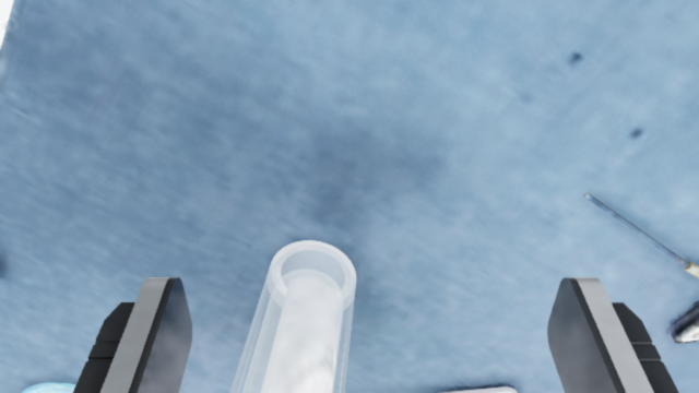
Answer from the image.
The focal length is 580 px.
The distance between the lens and the clear jar located at <300, 330> is thirty-three centimetres.
In this image, the depth of the spot at <558, 340> is roughly thirteen centimetres.
As far as I can tell, the spot at <683, 325> is forty centimetres from the camera.
